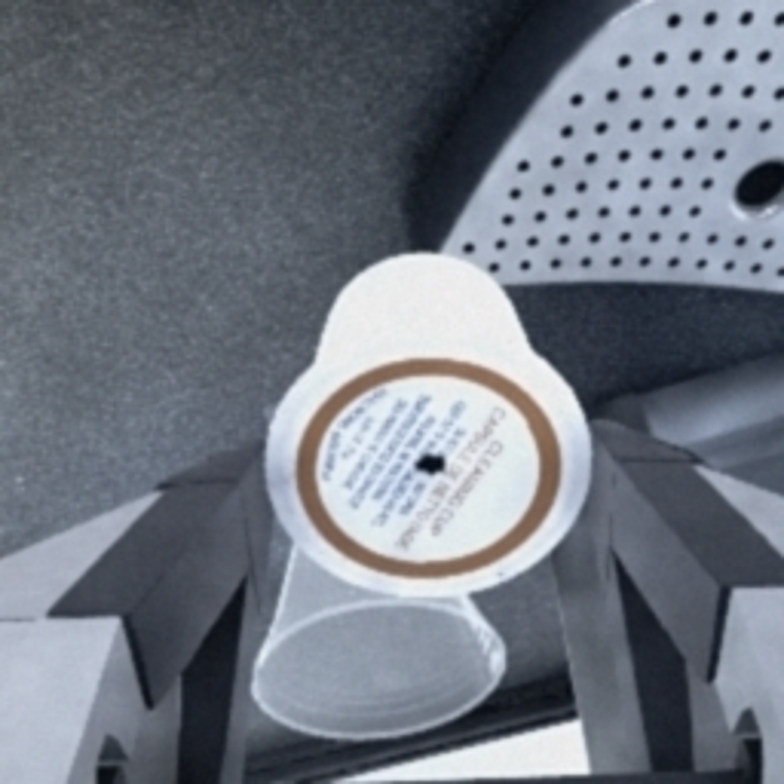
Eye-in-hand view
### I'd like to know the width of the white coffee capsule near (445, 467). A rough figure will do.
Around 2 inches.

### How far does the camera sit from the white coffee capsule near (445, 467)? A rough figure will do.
Around 7 inches.

